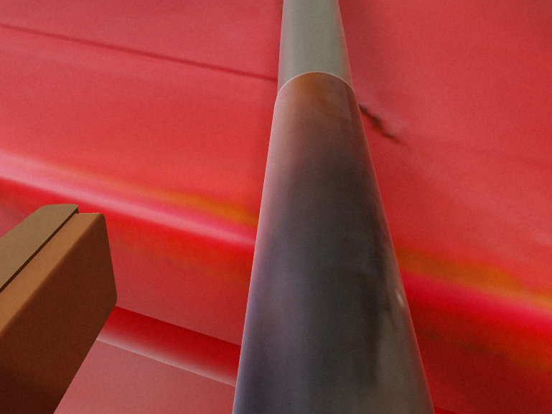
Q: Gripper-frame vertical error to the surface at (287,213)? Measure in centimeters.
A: down by 1 centimeter
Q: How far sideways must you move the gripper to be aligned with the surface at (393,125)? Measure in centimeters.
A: right by 2 centimeters
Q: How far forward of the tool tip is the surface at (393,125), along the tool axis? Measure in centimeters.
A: 11 centimeters
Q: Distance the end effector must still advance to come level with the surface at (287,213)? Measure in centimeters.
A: 3 centimeters
